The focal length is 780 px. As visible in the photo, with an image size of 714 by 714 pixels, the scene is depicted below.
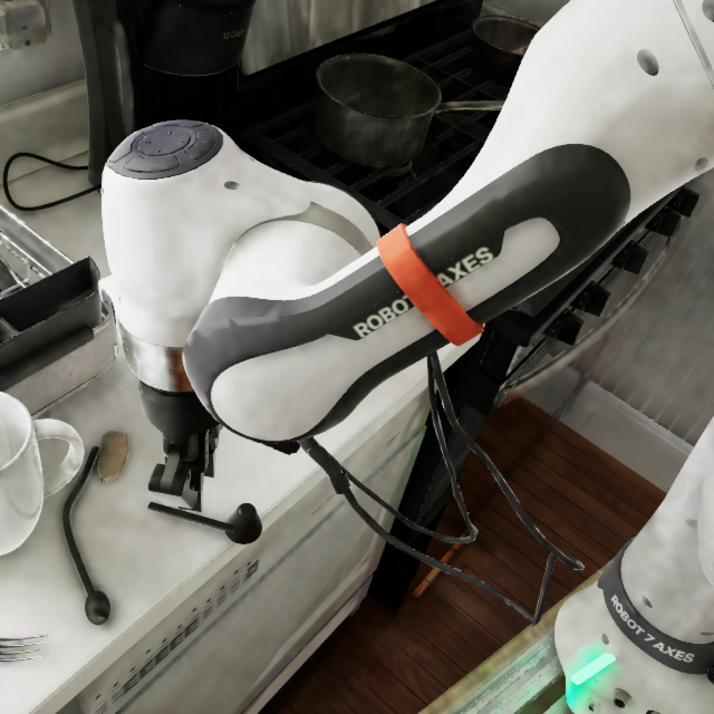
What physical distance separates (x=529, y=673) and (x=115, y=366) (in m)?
0.564

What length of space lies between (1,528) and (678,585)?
0.569 m

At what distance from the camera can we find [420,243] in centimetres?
36.7

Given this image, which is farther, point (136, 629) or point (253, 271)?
point (136, 629)

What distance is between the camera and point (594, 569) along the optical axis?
1861 millimetres

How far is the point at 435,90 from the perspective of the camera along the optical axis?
1.196m

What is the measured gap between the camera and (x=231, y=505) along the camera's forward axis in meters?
0.784

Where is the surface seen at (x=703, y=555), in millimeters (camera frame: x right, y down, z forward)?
(239, 137, 536)

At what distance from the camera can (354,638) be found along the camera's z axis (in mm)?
1649

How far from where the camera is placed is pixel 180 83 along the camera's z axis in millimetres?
1069

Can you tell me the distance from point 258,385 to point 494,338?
0.719 m

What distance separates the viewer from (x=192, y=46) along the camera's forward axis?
0.889m

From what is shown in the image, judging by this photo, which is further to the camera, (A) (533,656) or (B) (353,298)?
(A) (533,656)

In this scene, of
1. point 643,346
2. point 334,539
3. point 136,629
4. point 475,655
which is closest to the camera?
point 136,629

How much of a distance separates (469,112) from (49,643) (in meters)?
1.190

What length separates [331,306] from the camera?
38.8 cm

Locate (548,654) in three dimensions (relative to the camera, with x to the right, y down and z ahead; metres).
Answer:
(0.207, 0.321, 0.838)
